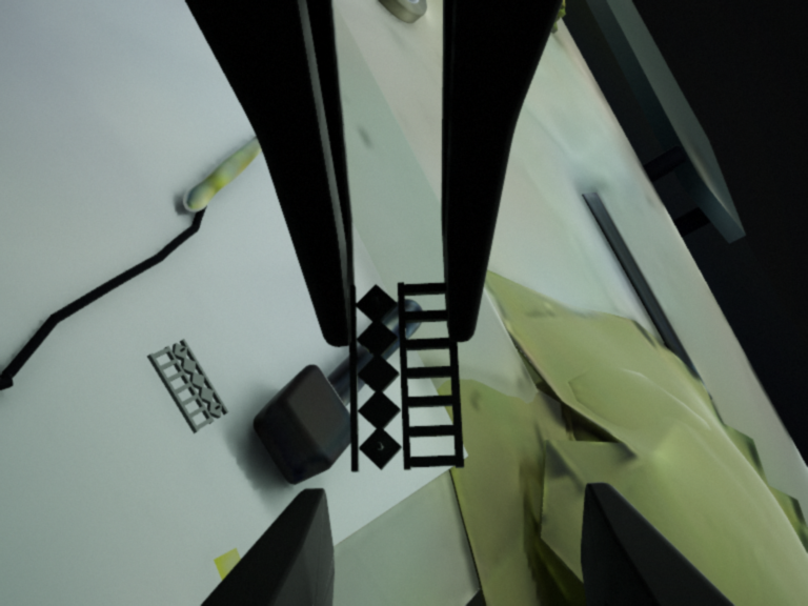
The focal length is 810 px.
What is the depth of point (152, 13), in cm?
33.5
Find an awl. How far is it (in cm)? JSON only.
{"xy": [237, 165], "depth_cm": 31.8}
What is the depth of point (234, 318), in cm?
28.8
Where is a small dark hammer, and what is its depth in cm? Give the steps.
Position in the image: (316, 413)
Opposite edges: (285, 385), (347, 446)
Size in pixels = √((347 - 285)² + (446 - 385)²) = 87 px
Physical size ≈ 3.0 cm
Depth = focal length · physical size / size in pixels = 810 · 3.0 / 87 = 27.9 cm
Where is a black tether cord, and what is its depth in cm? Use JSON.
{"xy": [196, 224], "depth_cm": 29.1}
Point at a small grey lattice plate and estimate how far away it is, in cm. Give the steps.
Position in the image: (184, 366)
Opposite edges: (165, 347), (211, 422)
Size in pixels = √((211 - 165)² + (422 - 347)²) = 88 px
Physical size ≈ 2.8 cm
Depth = focal length · physical size / size in pixels = 810 · 2.8 / 88 = 25.8 cm
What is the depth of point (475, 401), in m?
0.395
